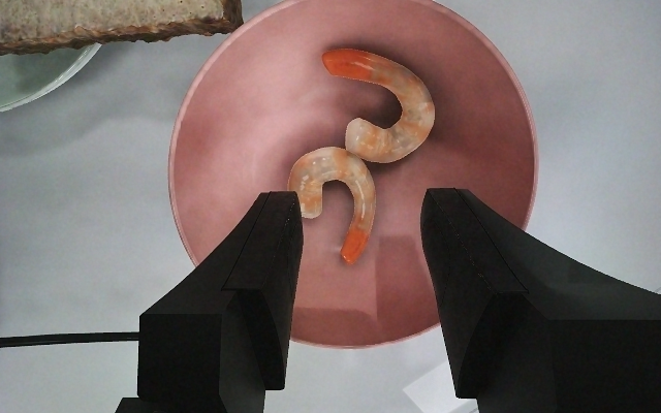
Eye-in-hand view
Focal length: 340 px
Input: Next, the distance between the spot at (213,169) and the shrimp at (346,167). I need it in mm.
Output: 58mm
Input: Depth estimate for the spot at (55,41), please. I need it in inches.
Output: 5in
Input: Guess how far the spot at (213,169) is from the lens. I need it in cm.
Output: 14cm
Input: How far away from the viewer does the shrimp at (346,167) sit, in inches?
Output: 6in
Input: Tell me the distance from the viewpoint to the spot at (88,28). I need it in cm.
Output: 12cm
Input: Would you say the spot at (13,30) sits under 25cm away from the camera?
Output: Yes
